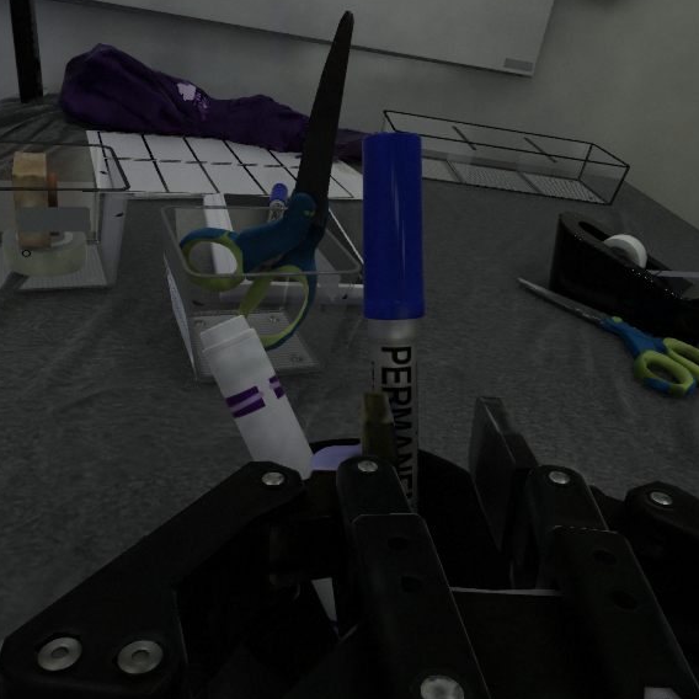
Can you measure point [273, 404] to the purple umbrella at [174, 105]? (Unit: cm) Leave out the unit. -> 73.0
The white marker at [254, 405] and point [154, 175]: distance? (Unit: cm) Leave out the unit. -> 57.0
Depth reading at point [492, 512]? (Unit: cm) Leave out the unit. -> 14.8
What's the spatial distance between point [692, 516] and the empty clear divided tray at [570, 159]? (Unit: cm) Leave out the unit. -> 79.5
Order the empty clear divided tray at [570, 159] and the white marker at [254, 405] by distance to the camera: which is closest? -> white marker
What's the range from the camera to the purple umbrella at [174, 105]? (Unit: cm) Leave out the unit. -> 78.5
